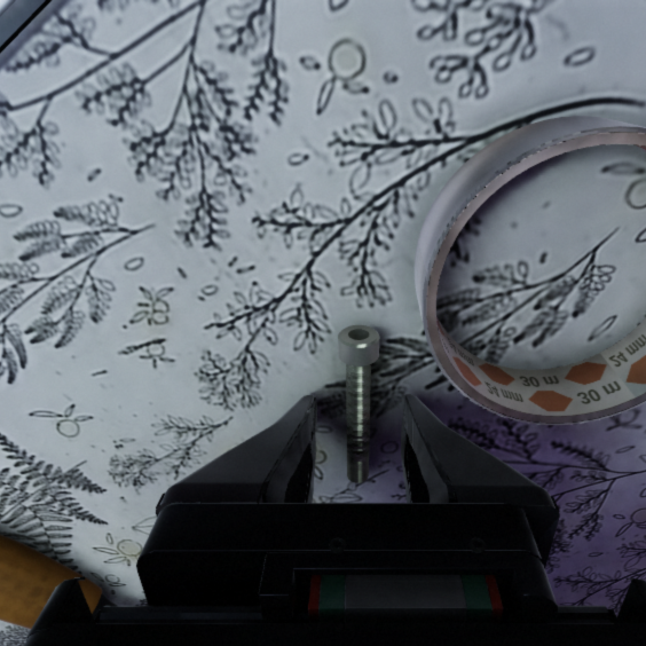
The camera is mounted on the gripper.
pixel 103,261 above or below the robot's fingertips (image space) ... above
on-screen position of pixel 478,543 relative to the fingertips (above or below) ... below
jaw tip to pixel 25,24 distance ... 153 millimeters
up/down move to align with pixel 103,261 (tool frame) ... 54 millimeters up
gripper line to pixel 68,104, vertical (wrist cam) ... 98 millimeters up
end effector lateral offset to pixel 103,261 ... 78 millimeters left
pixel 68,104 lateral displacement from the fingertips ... 77 millimeters left
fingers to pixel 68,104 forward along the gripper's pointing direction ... 5 millimeters
